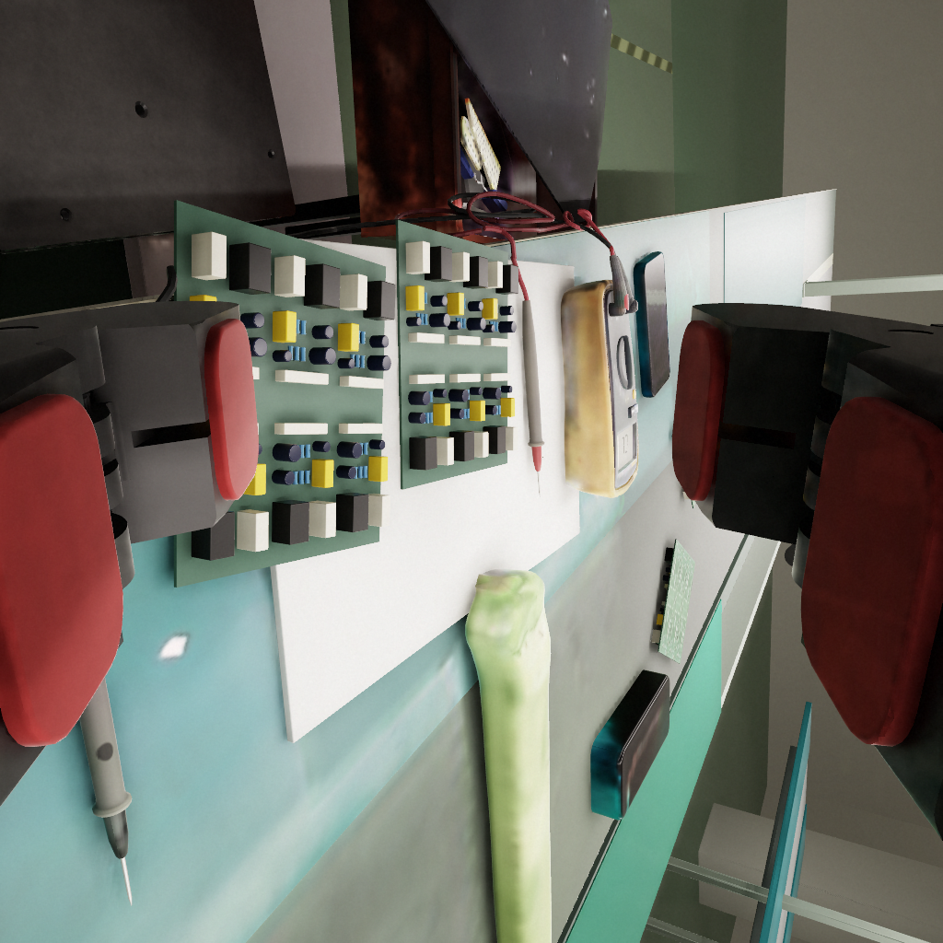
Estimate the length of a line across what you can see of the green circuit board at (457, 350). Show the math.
Physical span ≈ 14.6 cm
Opposite edges: (457, 237), (457, 476)
Span in pixels = 476 - 237 = 239 px
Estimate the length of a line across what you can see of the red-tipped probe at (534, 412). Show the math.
Physical span ≈ 14.6 cm
Opposite edges: (528, 300), (539, 494)
Span in pixels = √((539 - 528)² + (494 - 300)²) = 194 px
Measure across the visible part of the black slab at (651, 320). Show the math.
Physical span ≈ 15.0 cm
Opposite edges: (648, 255), (655, 395)
Span in pixels = √((655 - 648)² + (395 - 255)²) = 140 px
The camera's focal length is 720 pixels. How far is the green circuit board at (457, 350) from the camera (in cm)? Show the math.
Depth = focal length · physical span / span in pixels = 720 · 14.6 / 239 = 44.0 cm
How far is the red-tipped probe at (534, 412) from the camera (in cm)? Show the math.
Depth = focal length · physical span / span in pixels = 720 · 14.6 / 194 = 54.2 cm
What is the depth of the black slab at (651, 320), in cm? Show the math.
Depth = focal length · physical span / span in pixels = 720 · 15.0 / 140 = 77.1 cm
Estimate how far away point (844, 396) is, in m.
0.088
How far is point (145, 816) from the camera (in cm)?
28.2
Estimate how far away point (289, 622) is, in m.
0.337
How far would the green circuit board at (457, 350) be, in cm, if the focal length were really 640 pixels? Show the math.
Depth = focal length · physical span / span in pixels = 640 · 14.6 / 239 = 39.1 cm
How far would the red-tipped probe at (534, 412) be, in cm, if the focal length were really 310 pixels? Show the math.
Depth = focal length · physical span / span in pixels = 310 · 14.6 / 194 = 23.3 cm
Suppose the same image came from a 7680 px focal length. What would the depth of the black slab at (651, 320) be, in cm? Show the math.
Depth = focal length · physical span / span in pixels = 7680 · 15.0 / 140 = 822.9 cm
